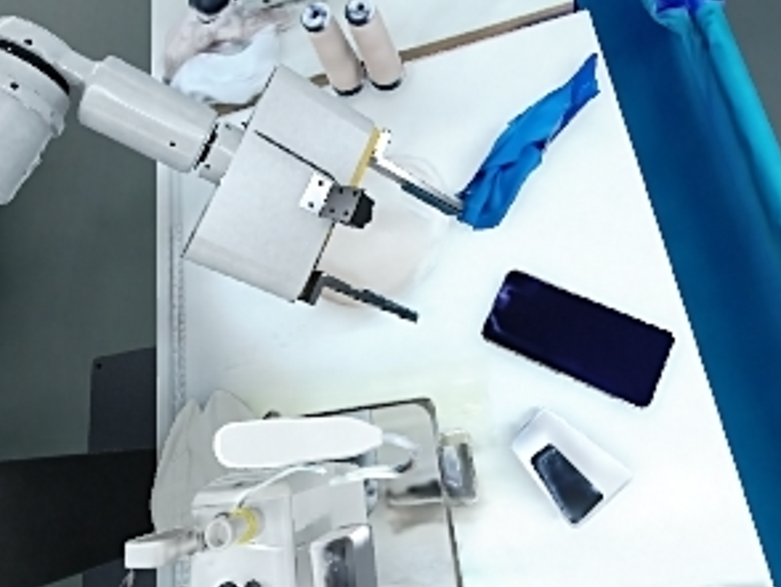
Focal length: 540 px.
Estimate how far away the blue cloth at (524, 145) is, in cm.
56.3
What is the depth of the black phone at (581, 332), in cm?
50.1
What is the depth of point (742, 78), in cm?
52.8
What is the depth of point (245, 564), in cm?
31.0
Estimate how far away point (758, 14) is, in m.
1.325
